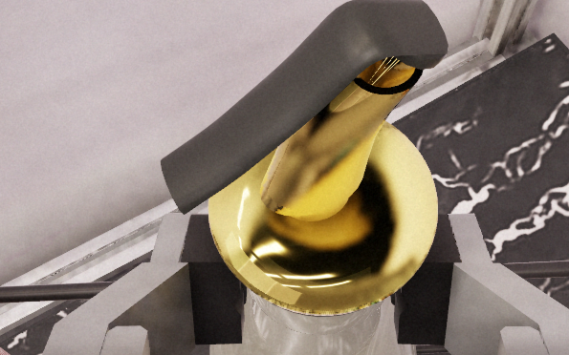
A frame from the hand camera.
I want to know how far the spot at (431, 189) is from the camera. Reply in plain English.
Answer:
12.5 cm.
I need to know if the spot at (112, 242) is closer than 100 cm to the camera. (Y/N)
Answer:
Y
If I drew a straight line from the spot at (112, 242) to the spot at (144, 182), how long would it be? Reply in plain English.
Answer:
Just about 4.9 cm.
Please tell me the depth of the spot at (53, 351) as seen from the camera. Reply in plain English.
Answer:
Somewhere near 11.4 cm.
Distance of the spot at (562, 156) from the lens? Reply in plain English.
Answer:
58.1 cm from the camera.
